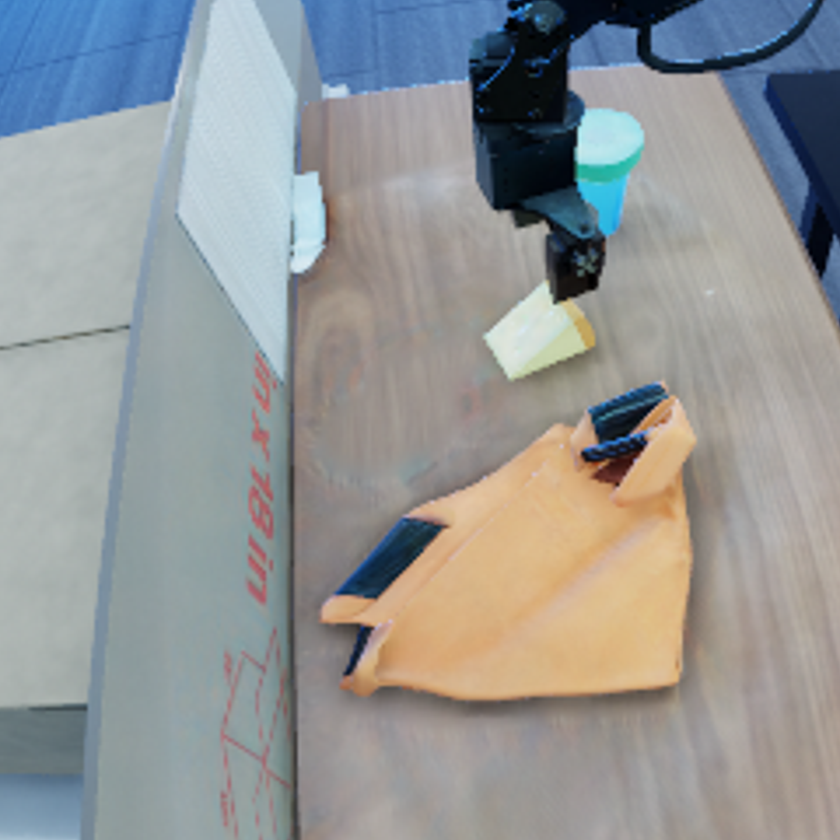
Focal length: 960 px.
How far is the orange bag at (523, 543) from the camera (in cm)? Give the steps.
Physical size ~ 16.5 cm
Edge pixels: (371, 551), (689, 535)
Size in the image = sqrt((689 - 371)**2 + (551 - 535)**2) = 318 px
Distance = focal length * physical size / size in the image = 960 * 16.5 / 318 = 49.8 cm
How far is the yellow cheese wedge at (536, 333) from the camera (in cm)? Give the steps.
Physical size ~ 5.8 cm
Edge pixels: (497, 357), (579, 308)
Size in the image = sqrt((579 - 497)**2 + (357 - 308)**2) = 96 px
Distance = focal length * physical size / size in the image = 960 * 5.8 / 96 = 58.0 cm
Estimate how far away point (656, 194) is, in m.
0.647
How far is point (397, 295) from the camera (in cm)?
61.6
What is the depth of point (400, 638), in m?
0.470
